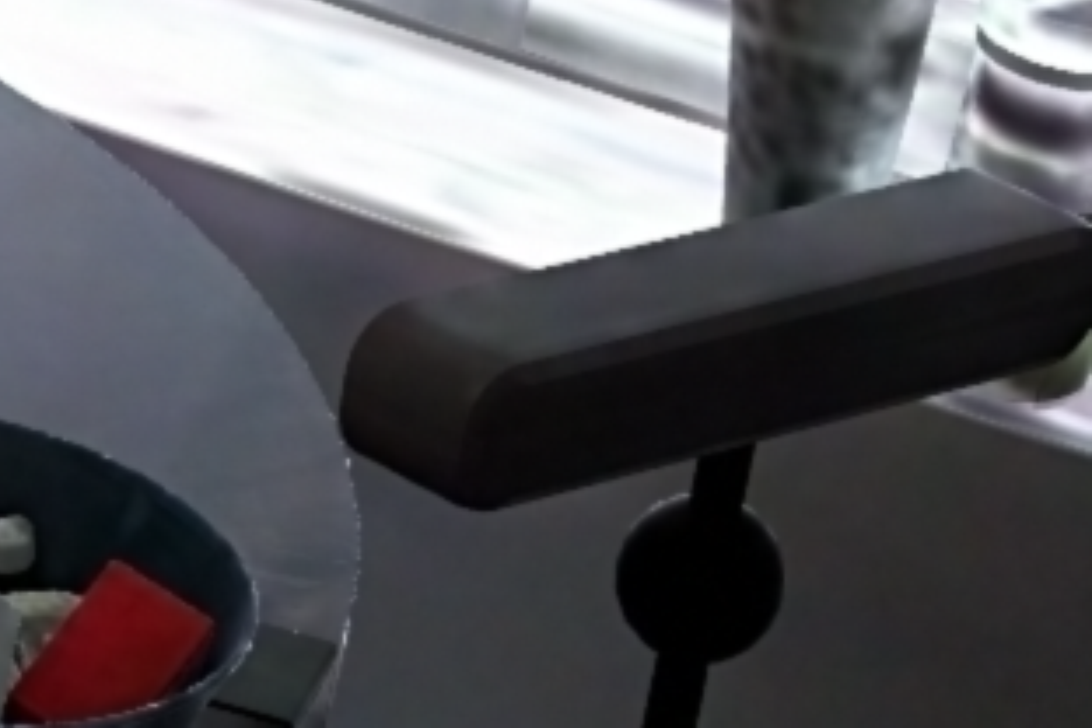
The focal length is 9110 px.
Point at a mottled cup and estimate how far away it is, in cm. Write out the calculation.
Position in the image: (817, 106)
Endpoints: (732, 30), (927, 36)
Size in pixels = √((927 - 732)² + (36 - 30)²) = 195 px
Real size ≈ 6.5 cm
Distance = focal length · real size / size in pixels = 9110 · 6.5 / 195 = 303.7 cm
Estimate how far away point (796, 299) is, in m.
1.655
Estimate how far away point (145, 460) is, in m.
2.506
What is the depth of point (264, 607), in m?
2.437
